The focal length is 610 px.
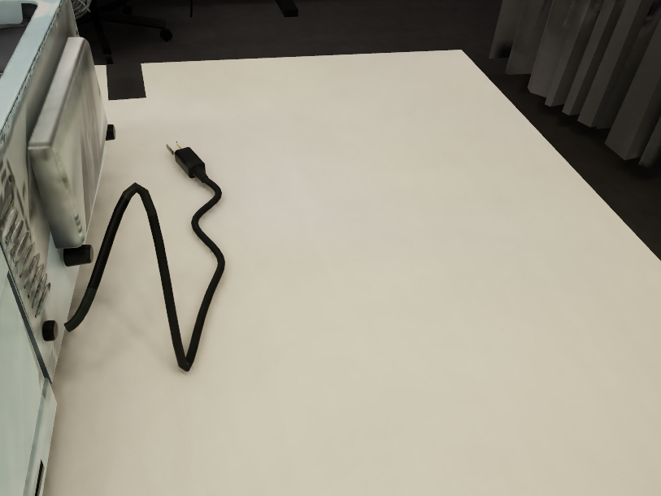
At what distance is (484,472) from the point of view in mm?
444

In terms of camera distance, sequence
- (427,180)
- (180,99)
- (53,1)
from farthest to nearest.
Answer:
(180,99) → (427,180) → (53,1)

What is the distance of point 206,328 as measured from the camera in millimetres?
524

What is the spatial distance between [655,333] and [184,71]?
69.5 centimetres

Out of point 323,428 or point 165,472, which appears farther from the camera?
point 323,428

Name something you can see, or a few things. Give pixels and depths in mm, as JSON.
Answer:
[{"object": "black power cord", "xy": [183, 161], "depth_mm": 688}]

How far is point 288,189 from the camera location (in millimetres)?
689

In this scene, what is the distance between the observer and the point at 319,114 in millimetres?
825

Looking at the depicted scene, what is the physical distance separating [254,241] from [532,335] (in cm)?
27.9

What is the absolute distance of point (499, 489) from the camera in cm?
43.5

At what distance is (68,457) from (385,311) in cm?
28.8

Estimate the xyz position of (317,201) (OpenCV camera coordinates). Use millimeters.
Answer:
(-15, -52, 677)

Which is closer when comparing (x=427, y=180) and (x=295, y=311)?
(x=295, y=311)

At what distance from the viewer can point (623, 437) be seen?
0.478 meters

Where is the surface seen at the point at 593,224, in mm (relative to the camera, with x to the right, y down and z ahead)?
(286, -25, 682)

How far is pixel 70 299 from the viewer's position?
490mm

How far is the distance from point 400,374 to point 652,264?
0.313 metres

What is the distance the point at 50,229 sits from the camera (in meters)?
0.444
